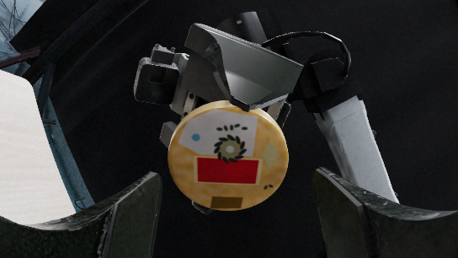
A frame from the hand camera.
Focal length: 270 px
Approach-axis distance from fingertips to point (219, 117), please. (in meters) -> 0.018
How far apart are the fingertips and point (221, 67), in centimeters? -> 6.9
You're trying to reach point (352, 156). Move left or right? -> right
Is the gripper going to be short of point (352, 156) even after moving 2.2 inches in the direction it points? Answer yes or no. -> Yes.
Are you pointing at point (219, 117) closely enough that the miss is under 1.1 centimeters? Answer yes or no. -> No.
